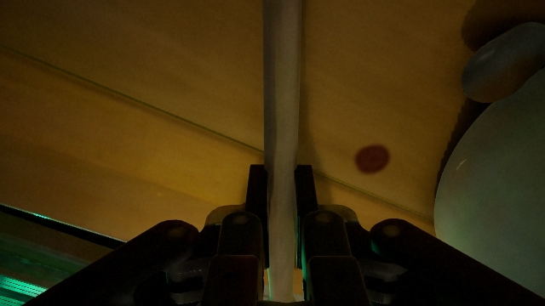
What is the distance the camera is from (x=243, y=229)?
0.126 metres

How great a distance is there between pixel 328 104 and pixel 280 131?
7.5 cm

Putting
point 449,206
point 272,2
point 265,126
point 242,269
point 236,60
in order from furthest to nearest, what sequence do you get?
1. point 449,206
2. point 236,60
3. point 265,126
4. point 272,2
5. point 242,269

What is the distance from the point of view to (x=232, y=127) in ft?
0.735

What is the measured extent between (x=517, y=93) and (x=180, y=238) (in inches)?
7.15

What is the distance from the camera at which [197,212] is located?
24.6 centimetres

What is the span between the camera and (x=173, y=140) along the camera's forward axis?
8.78 inches

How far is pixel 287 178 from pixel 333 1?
0.286ft

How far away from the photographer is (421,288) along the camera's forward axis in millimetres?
126

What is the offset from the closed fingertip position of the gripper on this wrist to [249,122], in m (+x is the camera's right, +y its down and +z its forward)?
(-0.015, -0.028, 0.048)

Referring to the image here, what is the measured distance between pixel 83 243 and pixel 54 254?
2.9cm

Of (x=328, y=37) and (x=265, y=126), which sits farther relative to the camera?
(x=328, y=37)

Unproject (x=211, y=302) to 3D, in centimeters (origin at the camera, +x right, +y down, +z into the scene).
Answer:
(-1.3, 3.1, 9.4)

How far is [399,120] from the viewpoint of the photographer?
0.234 meters

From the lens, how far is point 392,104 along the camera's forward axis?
0.229 m

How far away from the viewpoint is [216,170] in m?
0.235

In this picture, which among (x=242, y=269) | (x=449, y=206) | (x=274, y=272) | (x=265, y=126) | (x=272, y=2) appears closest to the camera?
(x=242, y=269)

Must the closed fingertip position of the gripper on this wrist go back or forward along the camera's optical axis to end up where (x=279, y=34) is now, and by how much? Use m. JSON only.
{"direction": "back", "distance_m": 0.035}

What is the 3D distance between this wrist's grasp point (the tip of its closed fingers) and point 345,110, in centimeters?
7.1

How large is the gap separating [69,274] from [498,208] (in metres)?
0.357

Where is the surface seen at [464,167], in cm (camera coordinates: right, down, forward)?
(9.6, 0.7, 22.7)

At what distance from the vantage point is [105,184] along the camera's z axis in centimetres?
23.0

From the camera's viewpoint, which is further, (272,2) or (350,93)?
(350,93)

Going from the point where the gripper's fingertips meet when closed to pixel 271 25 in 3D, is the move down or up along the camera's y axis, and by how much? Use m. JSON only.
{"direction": "up", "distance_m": 0.052}

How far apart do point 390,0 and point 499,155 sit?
0.086 m

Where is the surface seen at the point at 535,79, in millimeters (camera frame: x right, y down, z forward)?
(127, -36, 220)
